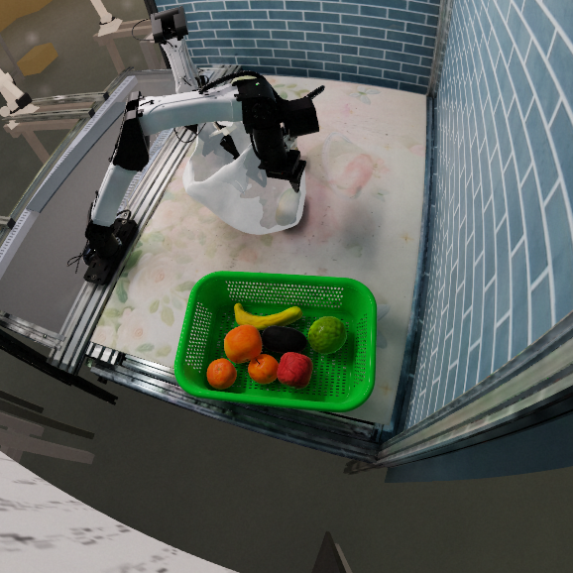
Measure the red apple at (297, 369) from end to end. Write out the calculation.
Physical span ≈ 6.6 cm
Endpoints: (278, 365), (312, 373)
Span in the image = sqrt((312 - 278)^2 + (373 - 365)^2) = 35 px
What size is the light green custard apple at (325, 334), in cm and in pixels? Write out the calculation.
Physical span ≈ 7.6 cm
Endpoints: (309, 343), (344, 326)
Span in the image = sqrt((344 - 309)^2 + (343 - 326)^2) = 39 px
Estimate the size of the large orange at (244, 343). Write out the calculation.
Physical span ≈ 7.4 cm
Endpoints: (225, 349), (260, 338)
Span in the image = sqrt((260 - 225)^2 + (349 - 338)^2) = 37 px
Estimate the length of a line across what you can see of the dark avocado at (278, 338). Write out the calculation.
Physical span ≈ 9.2 cm
Endpoints: (261, 336), (307, 343)
Span in the image = sqrt((307 - 261)^2 + (343 - 336)^2) = 47 px
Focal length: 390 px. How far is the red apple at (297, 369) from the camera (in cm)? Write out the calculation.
Distance = focal length * physical span / span in the image = 390 * 6.6 / 35 = 73.5 cm
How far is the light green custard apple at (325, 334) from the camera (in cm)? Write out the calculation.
Distance = focal length * physical span / span in the image = 390 * 7.6 / 39 = 76.0 cm
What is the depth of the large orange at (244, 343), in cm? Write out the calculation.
Distance = focal length * physical span / span in the image = 390 * 7.4 / 37 = 78.0 cm
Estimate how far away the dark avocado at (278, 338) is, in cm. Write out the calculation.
Distance = focal length * physical span / span in the image = 390 * 9.2 / 47 = 76.3 cm
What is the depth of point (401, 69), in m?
1.136
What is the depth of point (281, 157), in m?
0.755
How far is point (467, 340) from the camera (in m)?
0.444
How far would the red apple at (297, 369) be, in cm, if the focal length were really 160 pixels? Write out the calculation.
Distance = focal length * physical span / span in the image = 160 * 6.6 / 35 = 30.2 cm
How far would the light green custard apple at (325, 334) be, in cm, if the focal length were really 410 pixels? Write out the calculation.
Distance = focal length * physical span / span in the image = 410 * 7.6 / 39 = 79.9 cm
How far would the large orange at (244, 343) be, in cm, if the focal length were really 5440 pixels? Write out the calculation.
Distance = focal length * physical span / span in the image = 5440 * 7.4 / 37 = 1088.0 cm
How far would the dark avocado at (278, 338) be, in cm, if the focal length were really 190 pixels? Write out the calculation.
Distance = focal length * physical span / span in the image = 190 * 9.2 / 47 = 37.2 cm
